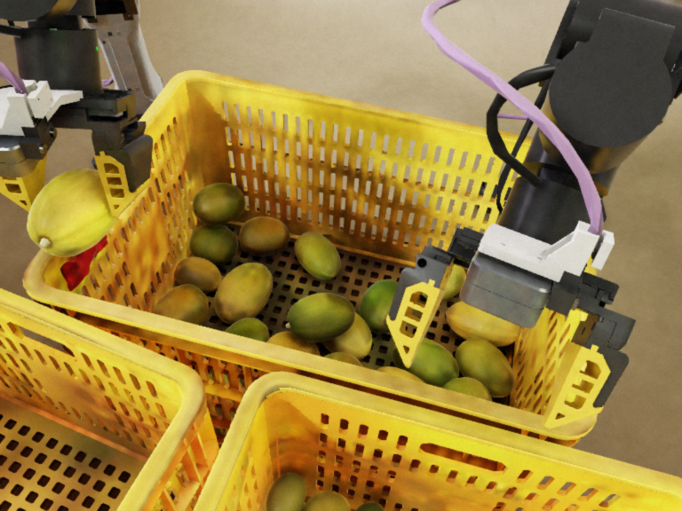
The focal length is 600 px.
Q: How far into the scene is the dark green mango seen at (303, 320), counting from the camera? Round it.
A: 69 cm.
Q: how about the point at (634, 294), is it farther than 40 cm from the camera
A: Yep.
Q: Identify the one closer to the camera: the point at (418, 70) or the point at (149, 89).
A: The point at (149, 89).
